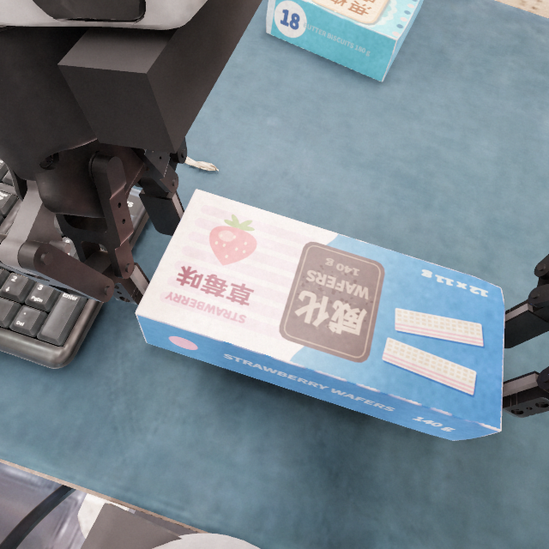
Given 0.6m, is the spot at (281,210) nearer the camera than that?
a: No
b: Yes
b

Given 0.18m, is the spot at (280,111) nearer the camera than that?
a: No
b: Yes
a

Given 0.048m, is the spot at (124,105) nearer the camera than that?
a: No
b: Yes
a

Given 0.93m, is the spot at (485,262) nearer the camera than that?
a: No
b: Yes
b

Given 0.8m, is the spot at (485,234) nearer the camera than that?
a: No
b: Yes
b

